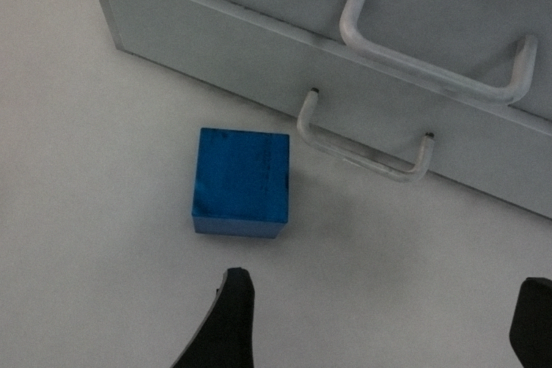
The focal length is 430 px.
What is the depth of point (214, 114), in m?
0.29
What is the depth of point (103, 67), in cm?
29.6
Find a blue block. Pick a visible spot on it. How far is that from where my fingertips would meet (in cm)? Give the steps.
Where the fingertips would meet: pixel (382, 303), depth ≈ 11.5 cm
Blue block: pixel (234, 171), depth ≈ 22.1 cm
Forward = object depth - fingertip depth = 22.1 - 11.5 = 10.6 cm
Right of the fingertips ≈ -4.0 cm
Down from the fingertips ≈ -2.6 cm
Distance = √(forward² + right² + down²) = √(10.6² + (-4.0)² + (-2.6)²) = 11.6 cm
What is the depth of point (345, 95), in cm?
22.3
